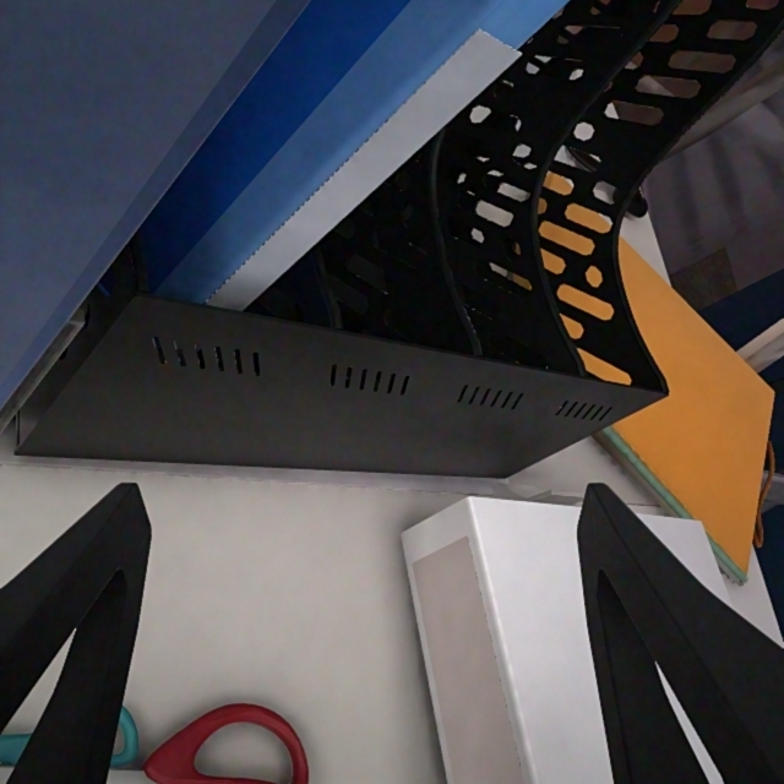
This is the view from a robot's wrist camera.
**After going 100 mm forward, am I still short of the turquoise scissors @ (x=129, y=746)? True or false?**
false

**How much more must the gripper move forward for its fingers to be level with the black file organizer @ (x=420, y=315)? In millimetres, please. Just the number.**
217

**Quick one: lateral offset from the jaws to the turquoise scissors @ (x=129, y=746)? In millimetres, please.**
102 left

**For alignment with the black file organizer @ (x=420, y=315), would you move the gripper left or right?**
right

**If the gripper were to line up with the surface at (x=446, y=776), would it shift left or right?**
right

**how much to nudge the hand left or right for the surface at (x=724, y=43)
In millimetres, please.**
194 right

**The surface at (x=501, y=548) - right of the hand or not? True or false?**
true

**What's the forward offset of the surface at (x=501, y=548) from the fingertips along the tool axis? In millimetres, please. Just the number.**
166

